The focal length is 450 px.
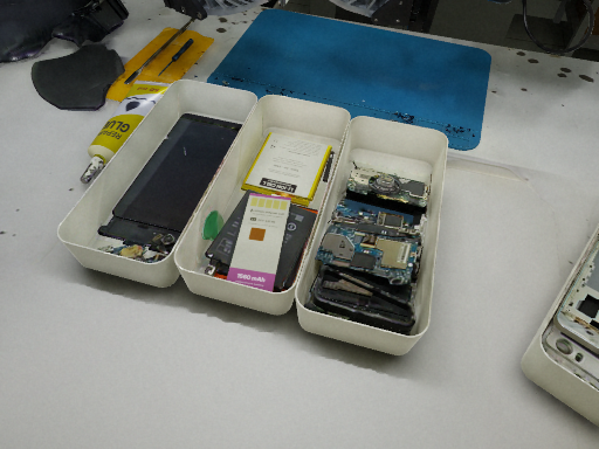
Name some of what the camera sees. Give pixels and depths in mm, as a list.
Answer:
- green circuit board (357, 179): 389 mm
- blue circuit board (385, 242): 340 mm
- yellow plastic sheet (200, 47): 546 mm
- off-white plastic container (558, 377): 278 mm
- black battery (293, 234): 356 mm

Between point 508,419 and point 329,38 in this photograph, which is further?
point 329,38

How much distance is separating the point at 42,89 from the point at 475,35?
200.0cm

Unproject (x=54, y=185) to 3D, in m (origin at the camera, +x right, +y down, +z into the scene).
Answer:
(-0.220, -0.035, 0.402)

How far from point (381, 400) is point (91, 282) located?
228 mm

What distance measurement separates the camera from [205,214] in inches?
13.75

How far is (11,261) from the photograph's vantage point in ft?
1.15

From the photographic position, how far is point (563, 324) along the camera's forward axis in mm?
306

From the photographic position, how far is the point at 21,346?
30.9 cm

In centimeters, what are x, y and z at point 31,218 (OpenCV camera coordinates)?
(-22.6, -0.5, 37.9)

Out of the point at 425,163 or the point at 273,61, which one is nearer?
the point at 425,163

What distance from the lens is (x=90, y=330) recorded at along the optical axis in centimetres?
31.8

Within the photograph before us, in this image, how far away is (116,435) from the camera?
27.5 cm

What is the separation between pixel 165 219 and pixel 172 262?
65mm

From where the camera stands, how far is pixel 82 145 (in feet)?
1.43

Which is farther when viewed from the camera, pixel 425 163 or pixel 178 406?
pixel 425 163

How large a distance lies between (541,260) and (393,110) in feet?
0.70

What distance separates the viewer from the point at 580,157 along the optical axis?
446 mm
